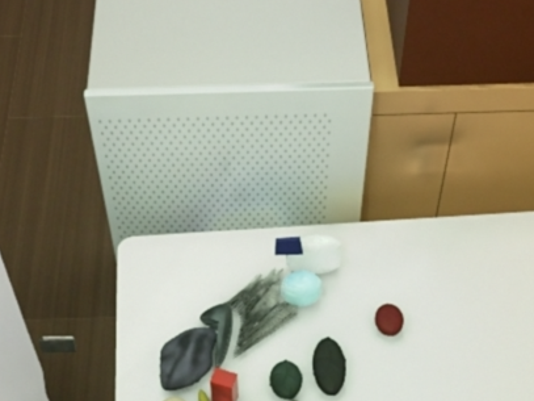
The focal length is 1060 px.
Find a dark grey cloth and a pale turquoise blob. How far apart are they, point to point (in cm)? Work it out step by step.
Dark grey cloth: pixel (198, 346), depth ≈ 227.0 cm
Pale turquoise blob: pixel (302, 293), depth ≈ 231.9 cm
Difference in the image plane ≈ 24.9 cm
Depth difference = 231.9 − 227.0 = 4.9 cm
Total distance = √(difference in the image plane² + depth difference²) = √(24.9² + 4.9²) = 25.4 cm
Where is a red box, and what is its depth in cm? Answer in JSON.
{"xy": [228, 391], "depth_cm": 216.2}
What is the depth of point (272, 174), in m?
2.546
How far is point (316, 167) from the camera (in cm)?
253.0
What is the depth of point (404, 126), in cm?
256.9
